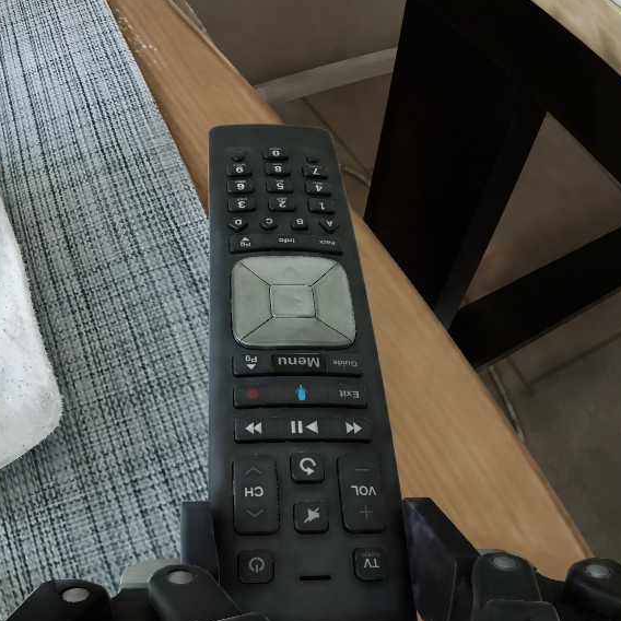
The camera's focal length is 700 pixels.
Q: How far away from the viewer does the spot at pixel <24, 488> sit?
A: Its depth is about 24.7cm.
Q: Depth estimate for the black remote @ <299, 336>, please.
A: I'd estimate 19.0cm.
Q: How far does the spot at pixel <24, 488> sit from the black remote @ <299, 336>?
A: Approximately 13.5cm.
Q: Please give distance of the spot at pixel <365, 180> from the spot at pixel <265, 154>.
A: approx 96.0cm
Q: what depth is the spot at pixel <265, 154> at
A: About 24.3cm from the camera.
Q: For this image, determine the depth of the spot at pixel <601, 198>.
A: Roughly 124.0cm.
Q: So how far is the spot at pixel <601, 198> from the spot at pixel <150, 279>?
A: Somewhere around 114.3cm.
